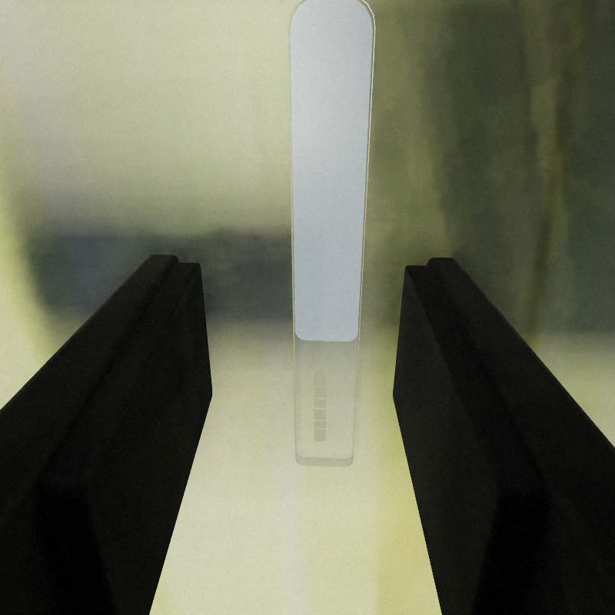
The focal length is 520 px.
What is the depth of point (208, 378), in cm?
7.7
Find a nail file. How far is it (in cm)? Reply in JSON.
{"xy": [327, 38], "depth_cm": 7.5}
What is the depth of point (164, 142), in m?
0.086
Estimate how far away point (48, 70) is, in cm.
8.2
